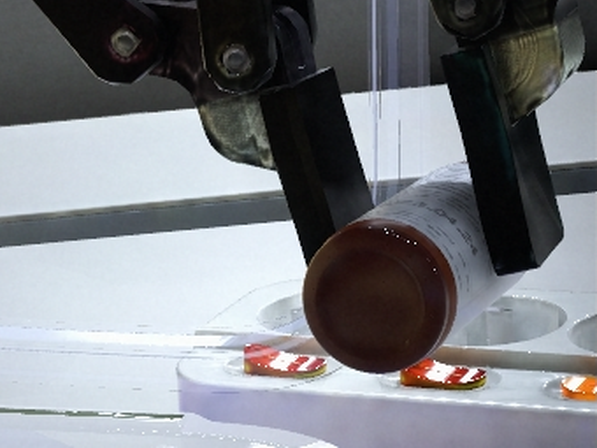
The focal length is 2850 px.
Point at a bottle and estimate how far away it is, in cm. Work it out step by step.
Position in the image: (445, 281)
Edge pixels: (367, 212), (448, 340)
Size in pixels = sqrt((448 - 367)**2 + (340 - 212)**2) = 151 px
Real size ~ 2.4 cm
Depth = focal length * real size / size in pixels = 2850 * 2.4 / 151 = 45.3 cm
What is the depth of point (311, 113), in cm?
46.9
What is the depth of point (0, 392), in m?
0.817
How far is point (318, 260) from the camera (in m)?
0.440
